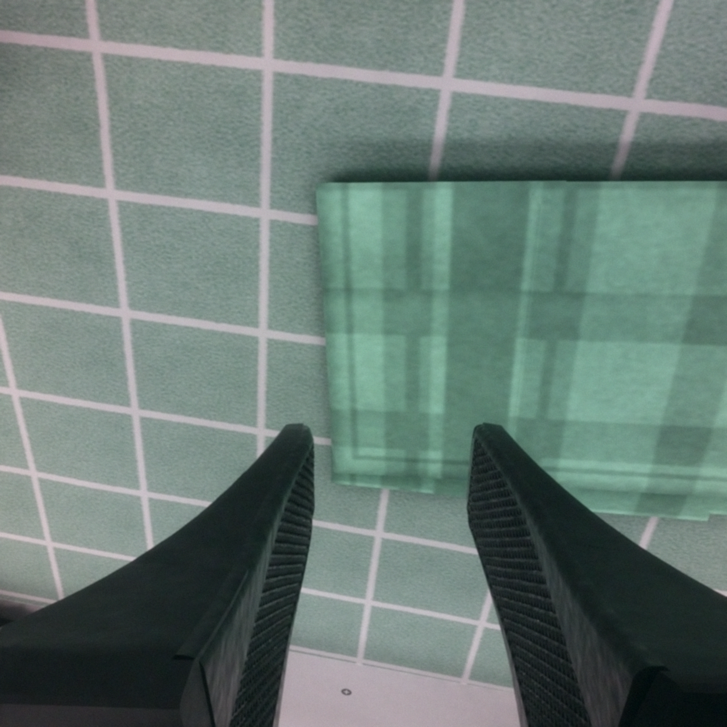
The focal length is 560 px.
### Tell me which of the surface at <717, 11> and the surface at <650, 505> sits nearer to the lens.
the surface at <717, 11>

### Pick the nearer of the surface at <498, 594> and the surface at <508, 5>.
the surface at <498, 594>

### distance camera the surface at <281, 30>
Give it in inches.
about 5.7 inches

### Compute the depth of the surface at <335, 251> in camera coordinates. Give it in inches.
about 6.1 inches

### In this picture, how far from the camera is the surface at <630, 405> in inches?
about 6.4 inches

### Estimate the real-world distance between the surface at <508, 5> and the surface at <335, 251>. Give it in inches.
about 2.8 inches

